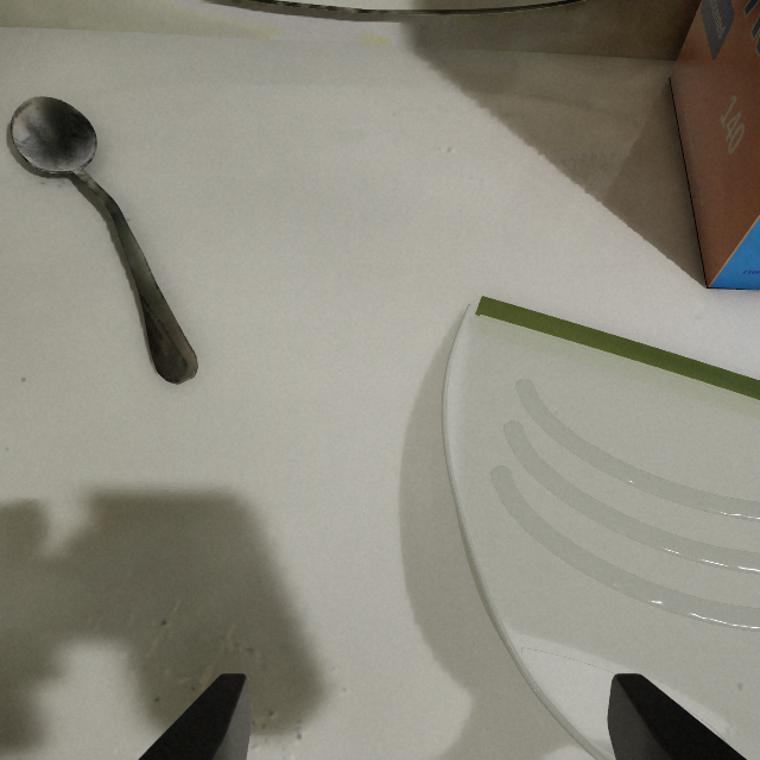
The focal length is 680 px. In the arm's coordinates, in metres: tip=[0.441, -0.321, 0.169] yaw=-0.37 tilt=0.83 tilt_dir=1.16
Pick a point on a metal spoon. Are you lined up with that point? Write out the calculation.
Metal spoon: at (56, 143)
Where the gripper would land if lowered straight down: (380, 739)
Gap right in the image ~ -0.169 m
Gap up in the image ~ 0.270 m
Image right, in the arm's axes = (cos(yaw), sin(yaw)) = (cos(-0.37), sin(-0.37)) = (0.932, -0.362)
Image up, in the arm's axes = (-sin(yaw), cos(yaw)) = (0.362, 0.932)
Move = gap right * image right + gap up * image up = -0.169 * (0.932, -0.362) + 0.270 * (0.362, 0.932) = (-0.060, 0.313) m
Goal = tip + move = (0.441, -0.321) + (-0.060, 0.313) = (0.381, -0.008) m
Distance to move = sqrt((-0.060)**2 + 0.313**2) = 0.319 m
Lined up (within 0.02 m)? 0.319 >= 0.02, so no
